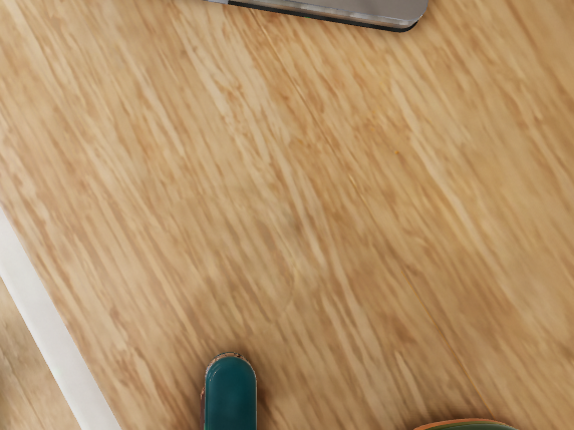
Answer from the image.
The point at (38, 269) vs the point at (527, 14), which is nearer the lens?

The point at (38, 269)

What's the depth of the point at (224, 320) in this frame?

Roughly 17.0 centimeters

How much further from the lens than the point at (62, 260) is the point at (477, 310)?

Roughly 3.1 centimeters

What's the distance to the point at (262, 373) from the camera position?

Roughly 16.9 centimeters

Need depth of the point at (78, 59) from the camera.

Roughly 17.6 centimeters

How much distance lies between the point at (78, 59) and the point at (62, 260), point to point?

Roughly 8.9 centimeters

